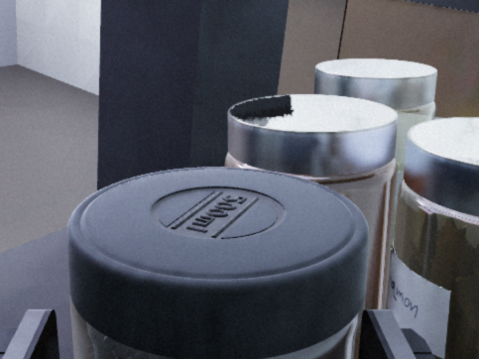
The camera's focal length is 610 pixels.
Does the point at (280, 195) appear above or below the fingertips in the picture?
Above.

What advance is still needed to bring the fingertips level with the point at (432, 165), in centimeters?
5.4 cm.

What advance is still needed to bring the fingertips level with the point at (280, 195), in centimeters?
2.6 cm.

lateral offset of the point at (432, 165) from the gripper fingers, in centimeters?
Right by 8.1 cm.

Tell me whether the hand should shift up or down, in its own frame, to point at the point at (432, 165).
Up.

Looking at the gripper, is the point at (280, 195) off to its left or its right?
Right.

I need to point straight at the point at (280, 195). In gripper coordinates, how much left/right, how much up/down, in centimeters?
Right by 2.3 cm and up by 3.0 cm.

